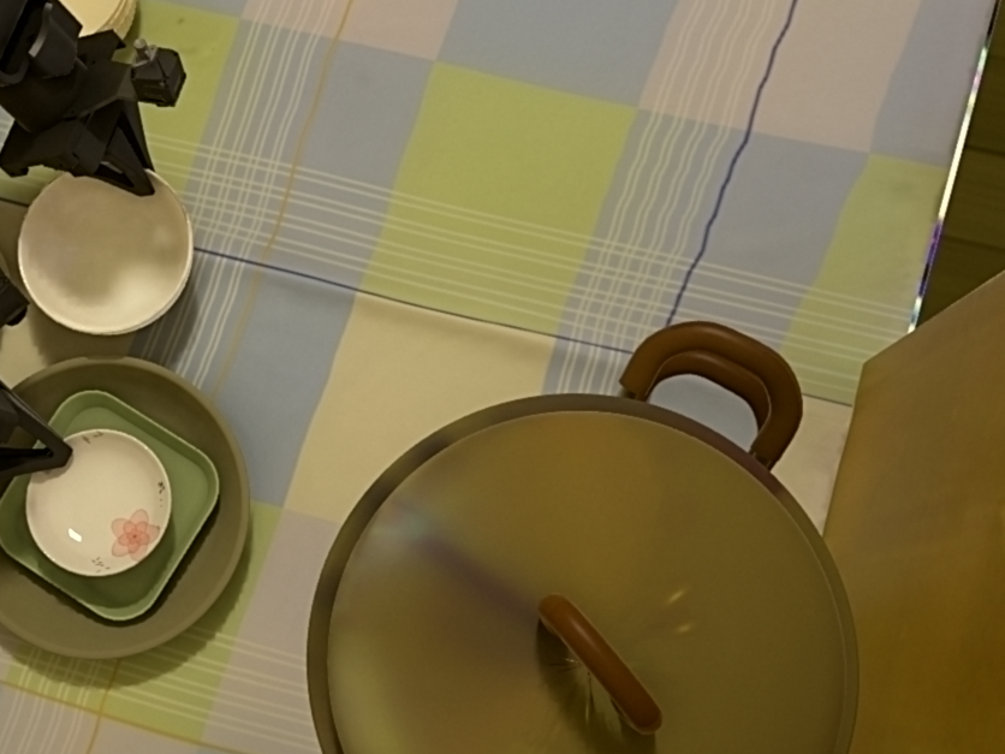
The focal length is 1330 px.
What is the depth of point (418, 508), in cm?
65.8
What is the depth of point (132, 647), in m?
0.901
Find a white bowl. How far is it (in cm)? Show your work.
Pixel: (138, 267)
Opposite edges: (18, 256), (193, 248)
Size in pixels = √((193 − 18)² + (256 − 248)²) = 175 px
True size ≈ 12.1 cm
Depth = focal length × true size / size in pixels = 1330 × 12.1 / 175 = 92.0 cm
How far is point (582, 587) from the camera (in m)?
0.629
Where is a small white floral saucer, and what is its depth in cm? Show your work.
Pixel: (116, 469)
Opposite edges: (49, 558), (150, 449)
Size in pixels = √((150 − 49)² + (558 − 449)²) = 149 px
True size ≈ 10.0 cm
Depth = focal length × true size / size in pixels = 1330 × 10.0 / 149 = 89.3 cm
